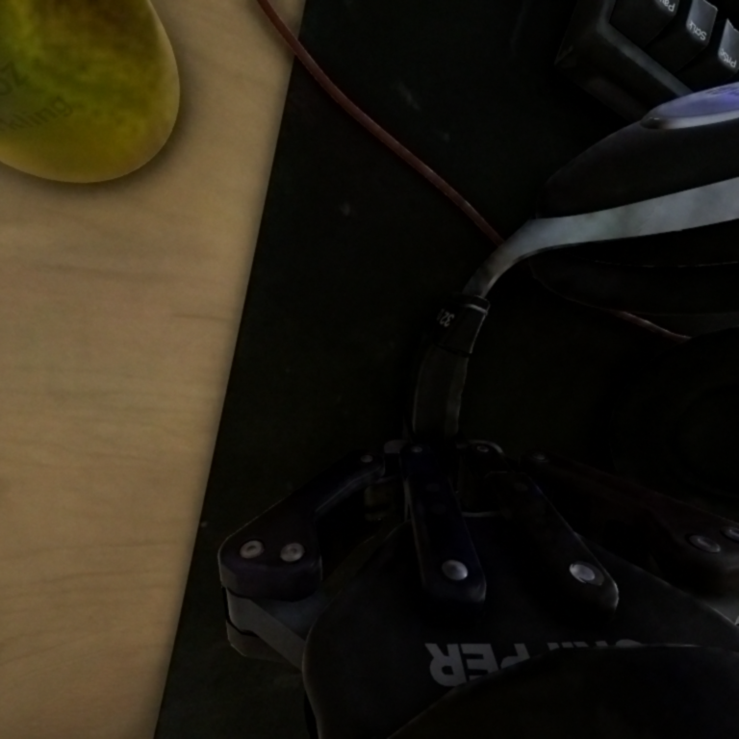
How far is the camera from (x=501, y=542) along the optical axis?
8.5 cm

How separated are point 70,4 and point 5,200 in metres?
0.083

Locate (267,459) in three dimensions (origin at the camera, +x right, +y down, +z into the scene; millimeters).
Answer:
(-48, 42, 166)

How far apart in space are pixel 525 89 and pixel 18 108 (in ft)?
0.598

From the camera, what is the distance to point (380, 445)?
179mm

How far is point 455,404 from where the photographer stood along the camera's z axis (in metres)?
0.139

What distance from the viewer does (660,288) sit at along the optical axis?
4.50 inches

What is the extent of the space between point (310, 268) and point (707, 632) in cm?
15.4

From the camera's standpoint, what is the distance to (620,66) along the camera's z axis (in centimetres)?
14.2

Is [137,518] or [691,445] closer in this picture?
[137,518]

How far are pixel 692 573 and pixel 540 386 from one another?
12.5cm

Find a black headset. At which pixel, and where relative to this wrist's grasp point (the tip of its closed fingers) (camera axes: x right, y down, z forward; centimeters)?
(673,232), offset (6.1, -6.9, -6.8)

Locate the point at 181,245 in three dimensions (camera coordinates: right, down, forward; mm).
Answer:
(-76, -50, 142)

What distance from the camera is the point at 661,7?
0.125m

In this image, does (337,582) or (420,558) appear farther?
(337,582)

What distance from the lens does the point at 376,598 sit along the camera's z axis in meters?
0.070

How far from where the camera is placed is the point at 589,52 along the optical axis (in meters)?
0.141
